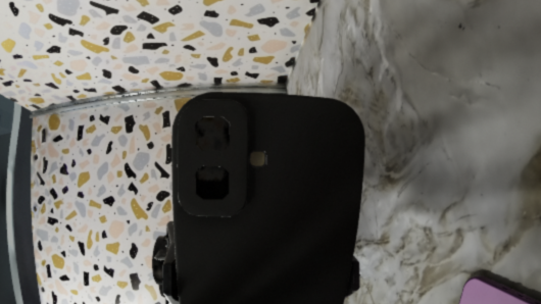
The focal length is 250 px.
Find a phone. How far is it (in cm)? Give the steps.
Location: (217, 133)
Edges: (195, 134), (229, 134)
Size in the image = 229 − 195 = 34 px
Physical size ≈ 1.2 cm
Distance from the camera = focal length × physical size / size in the image = 250 × 1.2 / 34 = 8.8 cm
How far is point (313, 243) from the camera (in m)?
0.10
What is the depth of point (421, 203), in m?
0.17
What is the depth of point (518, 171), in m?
0.08
